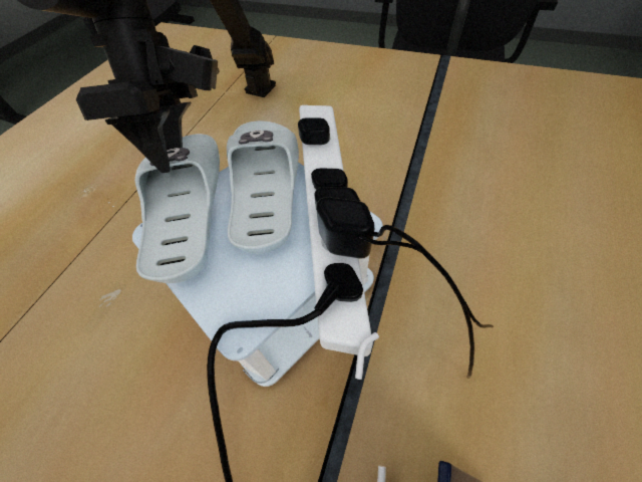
### Along the viewing direction, how far away is the large black charger at 341,235?
11.9 inches

### For this image, determine the depth of the small black charger at 318,127.
16.7 inches

### Report the depth value at the angled black plug at 347,288.
12.0 inches

### Can you estimate how far the large black charger at 341,235 is from the surface at 144,63?
11.0 inches

